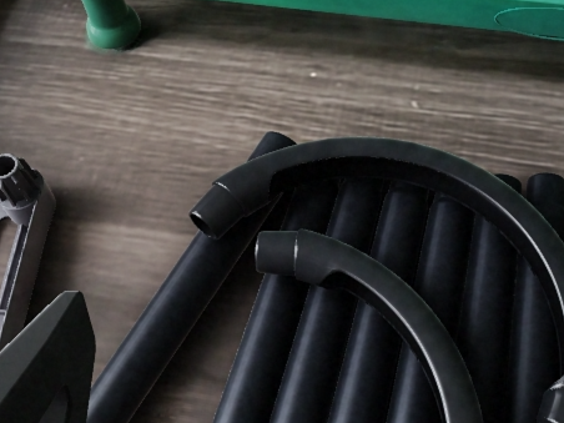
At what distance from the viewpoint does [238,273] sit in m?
0.418

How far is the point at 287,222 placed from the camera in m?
0.406

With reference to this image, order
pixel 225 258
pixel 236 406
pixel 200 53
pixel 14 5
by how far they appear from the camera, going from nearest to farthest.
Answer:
pixel 236 406 → pixel 225 258 → pixel 200 53 → pixel 14 5

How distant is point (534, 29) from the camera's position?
40.9 centimetres

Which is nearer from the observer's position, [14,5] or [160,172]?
[160,172]

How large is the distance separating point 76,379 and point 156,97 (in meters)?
0.354

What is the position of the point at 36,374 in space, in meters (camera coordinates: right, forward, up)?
(-0.034, 0.120, -0.022)

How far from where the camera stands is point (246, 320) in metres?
0.405

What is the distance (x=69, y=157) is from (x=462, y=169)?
0.701ft

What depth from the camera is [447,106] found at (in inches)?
17.75

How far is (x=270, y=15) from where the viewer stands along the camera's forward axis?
49.9 cm

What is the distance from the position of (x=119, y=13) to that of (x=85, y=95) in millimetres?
50

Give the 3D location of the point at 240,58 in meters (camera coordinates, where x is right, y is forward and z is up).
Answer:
(-0.024, 0.486, 0.087)

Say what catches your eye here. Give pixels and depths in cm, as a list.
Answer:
- black curved handle (342, 266): 36.3 cm

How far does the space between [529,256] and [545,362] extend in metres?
0.049

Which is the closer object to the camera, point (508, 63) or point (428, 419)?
point (428, 419)

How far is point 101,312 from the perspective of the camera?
1.369ft

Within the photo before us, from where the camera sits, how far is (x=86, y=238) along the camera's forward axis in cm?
43.9
